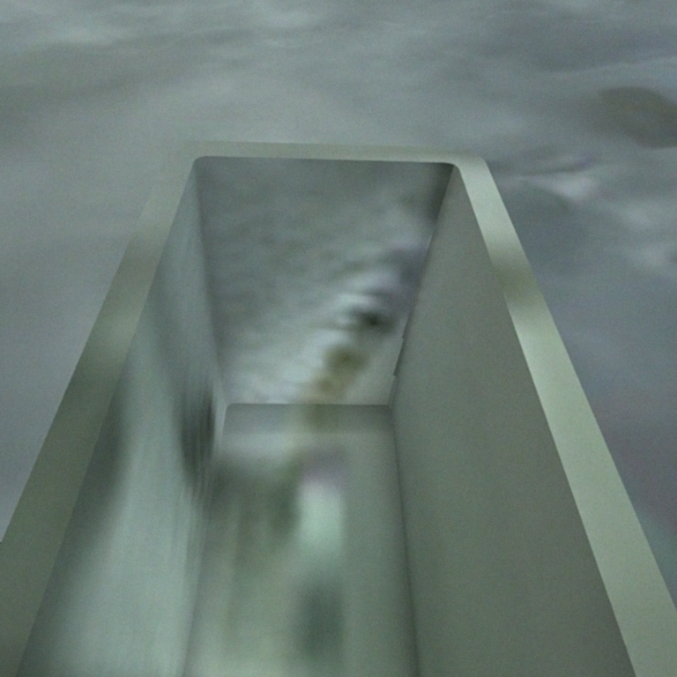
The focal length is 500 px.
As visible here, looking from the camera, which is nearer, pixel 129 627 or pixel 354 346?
pixel 129 627

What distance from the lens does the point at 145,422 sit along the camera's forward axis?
0.075 m

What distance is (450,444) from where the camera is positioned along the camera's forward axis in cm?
9.2

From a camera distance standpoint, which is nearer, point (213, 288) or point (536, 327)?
point (536, 327)

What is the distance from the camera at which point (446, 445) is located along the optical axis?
0.095 metres

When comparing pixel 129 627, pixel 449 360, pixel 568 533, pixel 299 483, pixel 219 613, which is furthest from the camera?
pixel 299 483

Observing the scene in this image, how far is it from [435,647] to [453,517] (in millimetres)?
29

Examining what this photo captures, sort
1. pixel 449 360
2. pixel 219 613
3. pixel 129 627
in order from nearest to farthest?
pixel 129 627
pixel 449 360
pixel 219 613

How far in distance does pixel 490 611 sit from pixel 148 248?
7.4 centimetres

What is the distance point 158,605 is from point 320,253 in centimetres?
7.8

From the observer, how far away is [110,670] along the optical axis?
6.6 centimetres

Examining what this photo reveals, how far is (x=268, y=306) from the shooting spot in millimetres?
129

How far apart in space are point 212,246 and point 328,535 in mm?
81

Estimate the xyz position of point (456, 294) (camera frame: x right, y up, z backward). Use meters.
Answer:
(0.022, 0.008, -0.094)

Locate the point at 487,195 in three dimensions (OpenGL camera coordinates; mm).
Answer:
(27, 26, -91)

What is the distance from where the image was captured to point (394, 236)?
0.112m

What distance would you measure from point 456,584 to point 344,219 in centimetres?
7.5

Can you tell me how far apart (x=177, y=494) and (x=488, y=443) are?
6.4 centimetres

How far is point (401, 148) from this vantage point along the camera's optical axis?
102 mm

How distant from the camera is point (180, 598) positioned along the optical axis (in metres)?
0.108

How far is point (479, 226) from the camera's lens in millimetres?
84

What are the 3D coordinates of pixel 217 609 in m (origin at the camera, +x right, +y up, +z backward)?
(-0.030, -0.067, -0.122)

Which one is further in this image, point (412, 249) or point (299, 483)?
point (299, 483)
